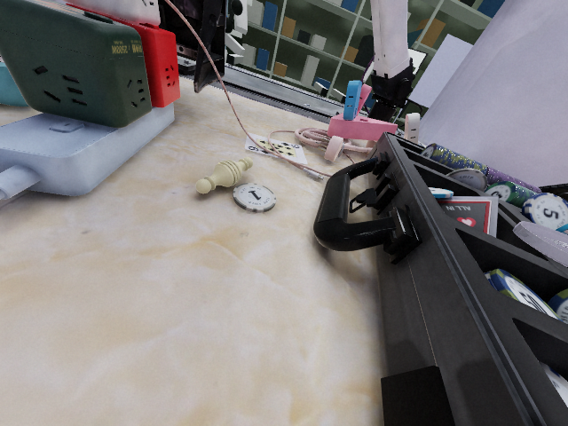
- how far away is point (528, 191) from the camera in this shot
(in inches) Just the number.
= 7.5
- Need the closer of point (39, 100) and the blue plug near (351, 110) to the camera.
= point (39, 100)
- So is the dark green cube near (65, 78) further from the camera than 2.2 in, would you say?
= Yes.
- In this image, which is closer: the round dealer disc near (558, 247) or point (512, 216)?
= round dealer disc near (558, 247)
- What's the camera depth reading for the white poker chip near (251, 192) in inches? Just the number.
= 6.7
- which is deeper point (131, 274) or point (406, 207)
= point (406, 207)
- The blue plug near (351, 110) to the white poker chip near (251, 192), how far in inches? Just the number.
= 9.8
